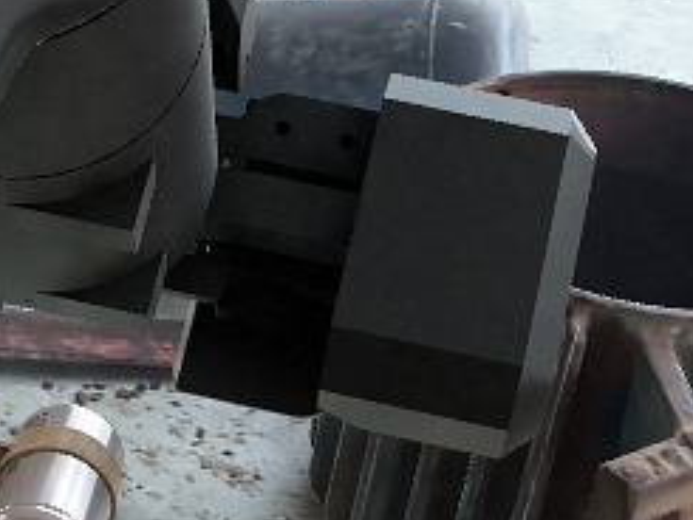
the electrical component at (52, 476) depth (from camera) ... 57.6 centimetres
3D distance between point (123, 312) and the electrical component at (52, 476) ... 18.0 centimetres
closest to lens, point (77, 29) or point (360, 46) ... point (77, 29)
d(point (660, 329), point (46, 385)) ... 19.9 centimetres
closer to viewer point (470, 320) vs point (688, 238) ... point (470, 320)
